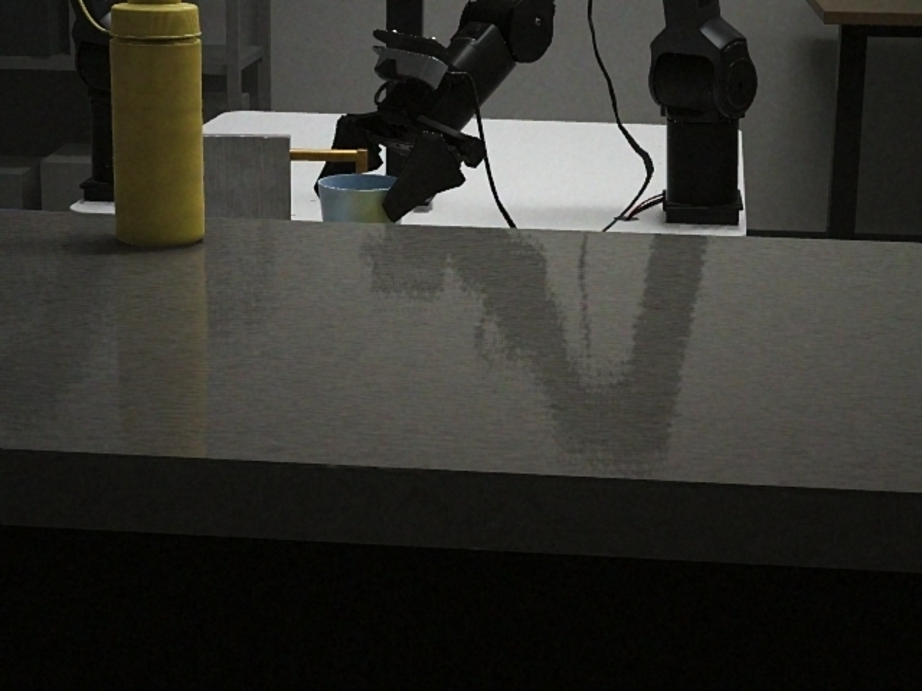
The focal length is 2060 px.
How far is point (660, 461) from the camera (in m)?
0.970
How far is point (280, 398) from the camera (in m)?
1.064
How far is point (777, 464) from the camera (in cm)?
96.8
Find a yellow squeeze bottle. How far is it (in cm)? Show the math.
Location: (146, 166)
Opposite edges: (155, 39), (159, 246)
Size in pixels = √((159 − 155)² + (246 − 39)²) = 207 px
Real size ≈ 14.1 cm
Distance from the camera = focal length × real size / size in pixels = 2060 × 14.1 / 207 = 140.3 cm
